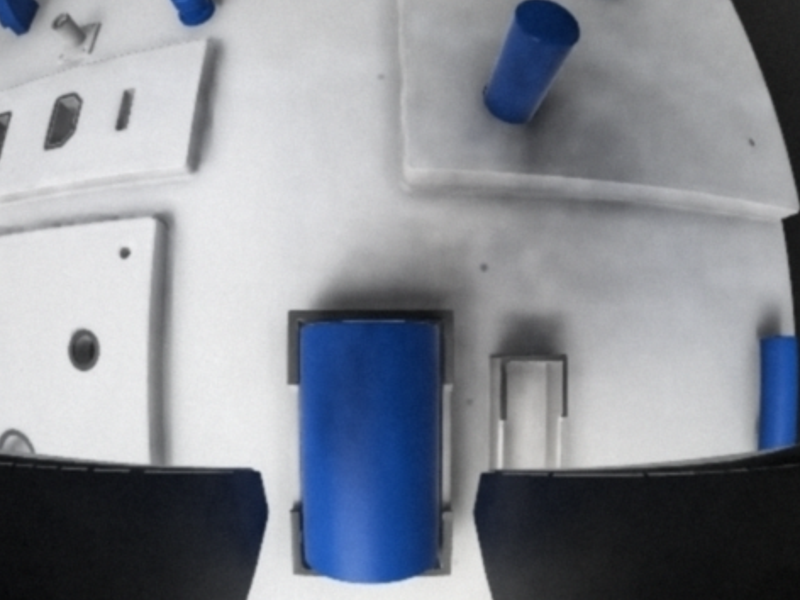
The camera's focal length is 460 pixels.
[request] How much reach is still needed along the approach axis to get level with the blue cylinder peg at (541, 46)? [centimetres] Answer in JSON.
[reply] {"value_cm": 4}
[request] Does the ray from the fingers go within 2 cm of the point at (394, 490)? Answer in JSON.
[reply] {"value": true}
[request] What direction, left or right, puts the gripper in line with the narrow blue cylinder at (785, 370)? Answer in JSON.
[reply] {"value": "right"}
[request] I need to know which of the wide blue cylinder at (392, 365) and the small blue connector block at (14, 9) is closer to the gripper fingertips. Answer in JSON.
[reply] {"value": "wide blue cylinder"}
